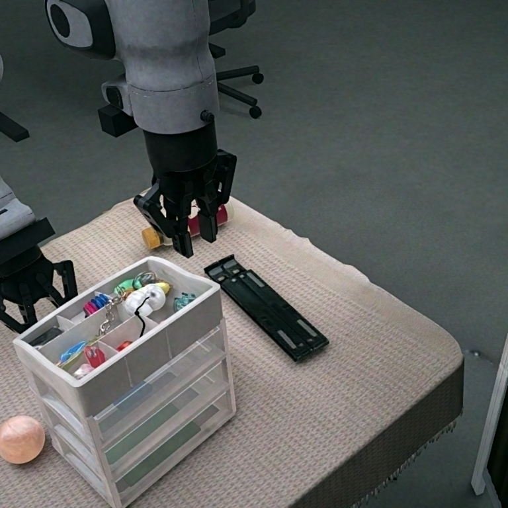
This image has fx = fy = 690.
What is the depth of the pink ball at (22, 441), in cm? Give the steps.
Actual size ~ 6.1 cm
Edges: (22, 415), (22, 463)
Apparent size = 463 - 415 = 48 px
Depth = focal length * actual size / apparent size = 690 * 6.1 / 48 = 87.7 cm
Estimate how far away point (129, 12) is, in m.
0.609
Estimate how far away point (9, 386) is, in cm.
104.8
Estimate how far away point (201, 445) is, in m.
0.948
